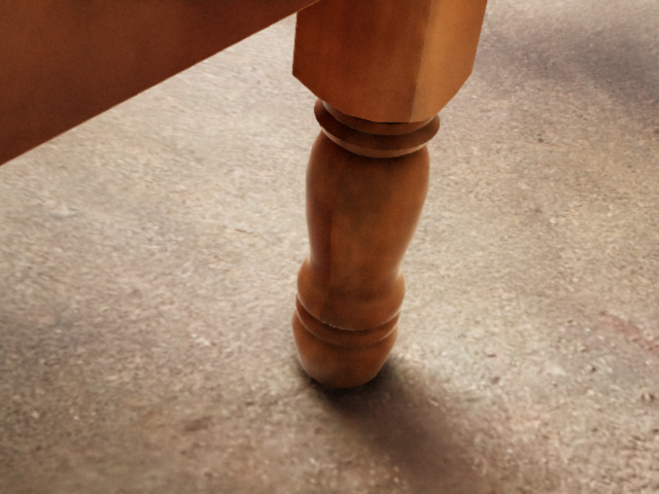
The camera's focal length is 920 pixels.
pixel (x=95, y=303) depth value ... 606 millimeters.
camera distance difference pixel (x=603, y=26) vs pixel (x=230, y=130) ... 235 millimeters.
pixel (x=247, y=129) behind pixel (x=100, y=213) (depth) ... 108 millimeters.
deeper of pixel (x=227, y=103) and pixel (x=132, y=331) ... Pixel (x=227, y=103).
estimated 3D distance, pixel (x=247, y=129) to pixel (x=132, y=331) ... 258 millimeters.
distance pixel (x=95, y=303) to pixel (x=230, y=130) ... 234 millimeters.
